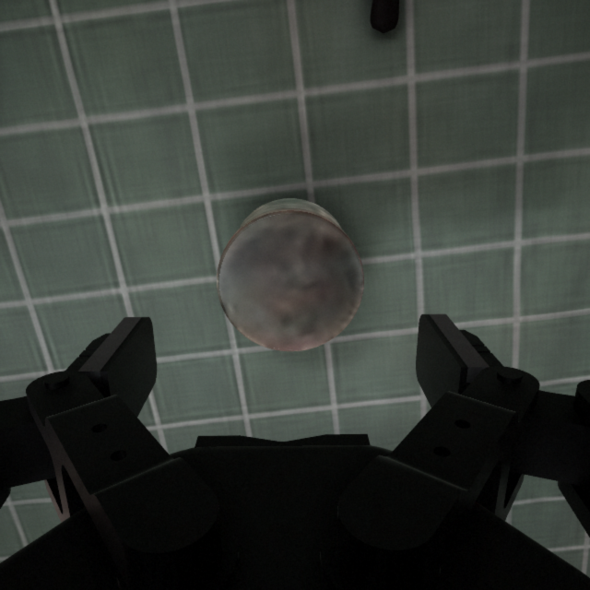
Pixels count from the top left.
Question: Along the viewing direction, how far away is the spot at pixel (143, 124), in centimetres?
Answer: 21.4cm

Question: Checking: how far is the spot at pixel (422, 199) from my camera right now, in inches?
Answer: 8.9in

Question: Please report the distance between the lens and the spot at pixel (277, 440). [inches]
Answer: 10.5in

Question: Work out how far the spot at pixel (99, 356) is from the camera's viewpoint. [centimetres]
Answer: 11.9cm

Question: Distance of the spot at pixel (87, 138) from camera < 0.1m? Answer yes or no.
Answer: No

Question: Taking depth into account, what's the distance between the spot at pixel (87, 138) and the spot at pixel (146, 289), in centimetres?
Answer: 7.2cm

